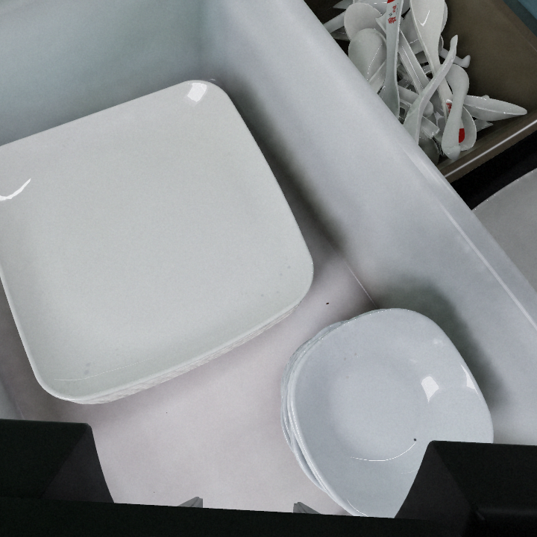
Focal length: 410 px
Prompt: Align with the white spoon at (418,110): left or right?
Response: right

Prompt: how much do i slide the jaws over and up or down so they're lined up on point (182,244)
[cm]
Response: left: 6.3, up: 3.3

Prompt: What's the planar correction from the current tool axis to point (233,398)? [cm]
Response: left: 2.0, down: 10.4

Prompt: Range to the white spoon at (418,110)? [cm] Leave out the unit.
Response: 35.3

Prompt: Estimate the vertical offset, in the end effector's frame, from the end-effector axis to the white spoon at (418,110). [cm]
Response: up: 14.2

